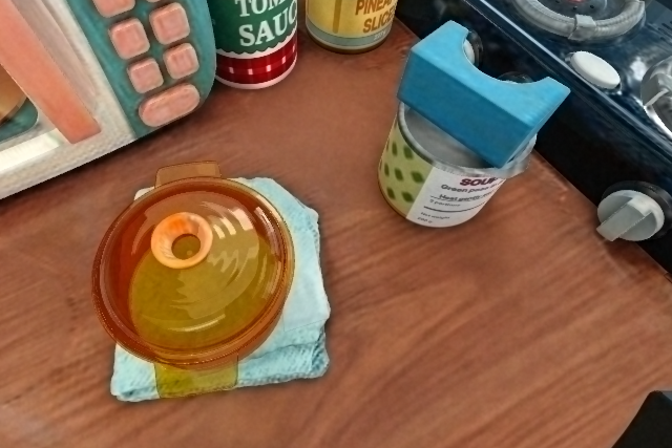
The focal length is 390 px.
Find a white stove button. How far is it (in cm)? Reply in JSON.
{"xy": [603, 69], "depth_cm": 22.6}
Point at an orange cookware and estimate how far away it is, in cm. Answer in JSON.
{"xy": [205, 296], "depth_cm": 15.5}
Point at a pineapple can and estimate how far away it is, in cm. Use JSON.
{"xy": [369, 8], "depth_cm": 26.4}
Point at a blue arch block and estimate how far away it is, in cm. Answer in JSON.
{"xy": [502, 120], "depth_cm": 16.2}
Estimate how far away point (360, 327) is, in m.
0.205
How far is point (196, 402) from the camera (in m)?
0.190
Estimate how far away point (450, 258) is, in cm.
22.2
